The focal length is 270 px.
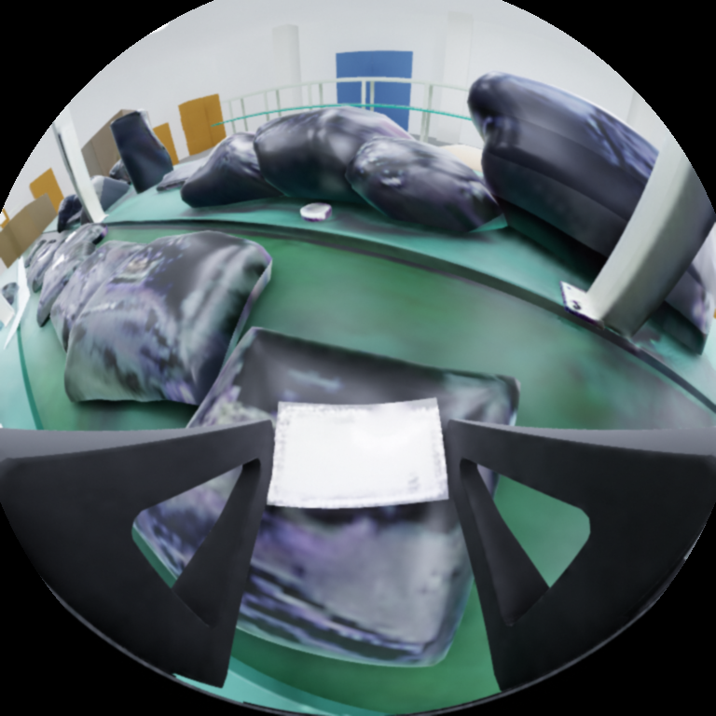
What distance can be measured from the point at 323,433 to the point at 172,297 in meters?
0.144

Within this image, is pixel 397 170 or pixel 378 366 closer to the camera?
pixel 378 366

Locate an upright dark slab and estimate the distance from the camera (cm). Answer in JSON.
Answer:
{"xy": [147, 153], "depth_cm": 39.2}

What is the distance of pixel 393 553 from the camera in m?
0.071

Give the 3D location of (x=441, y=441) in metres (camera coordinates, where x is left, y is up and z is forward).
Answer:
(-0.028, -0.028, 0.082)

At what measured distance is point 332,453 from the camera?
0.081 m

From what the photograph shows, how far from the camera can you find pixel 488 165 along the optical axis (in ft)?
0.599

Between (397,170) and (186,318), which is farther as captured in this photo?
(397,170)

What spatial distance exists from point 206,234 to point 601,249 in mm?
372

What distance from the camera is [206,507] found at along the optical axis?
8.0 cm

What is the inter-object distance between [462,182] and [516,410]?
0.207 metres

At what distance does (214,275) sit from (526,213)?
0.287m

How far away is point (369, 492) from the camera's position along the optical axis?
2.93 inches

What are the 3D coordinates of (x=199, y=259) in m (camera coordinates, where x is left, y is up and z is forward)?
(0.120, 0.074, 0.166)

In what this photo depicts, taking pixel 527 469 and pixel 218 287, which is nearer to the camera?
pixel 527 469

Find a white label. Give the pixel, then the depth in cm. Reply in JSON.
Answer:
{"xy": [400, 436], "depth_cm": 8.4}

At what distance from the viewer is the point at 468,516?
5.8 centimetres

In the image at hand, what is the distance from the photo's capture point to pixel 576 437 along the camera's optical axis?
0.098ft

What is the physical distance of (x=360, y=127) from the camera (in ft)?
0.664

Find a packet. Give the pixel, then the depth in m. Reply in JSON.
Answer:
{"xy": [199, 308], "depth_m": 0.145}
